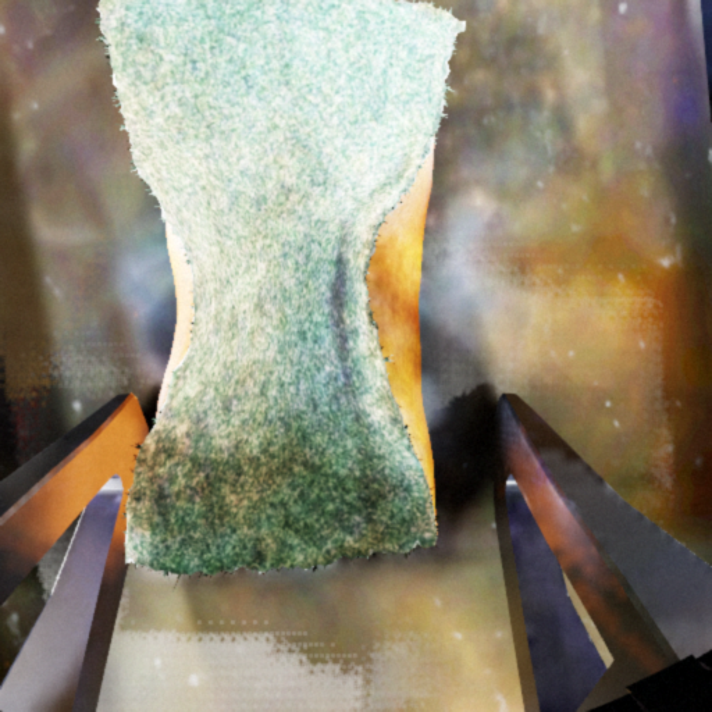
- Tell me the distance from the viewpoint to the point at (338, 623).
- about 117 mm
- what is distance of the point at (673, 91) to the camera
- about 110 mm
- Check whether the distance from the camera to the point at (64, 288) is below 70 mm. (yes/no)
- no
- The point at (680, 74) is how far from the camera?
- about 110 mm
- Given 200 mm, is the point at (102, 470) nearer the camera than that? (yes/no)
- yes
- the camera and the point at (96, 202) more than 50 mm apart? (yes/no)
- yes
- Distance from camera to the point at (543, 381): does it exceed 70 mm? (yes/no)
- yes
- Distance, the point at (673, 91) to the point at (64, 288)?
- about 129 mm
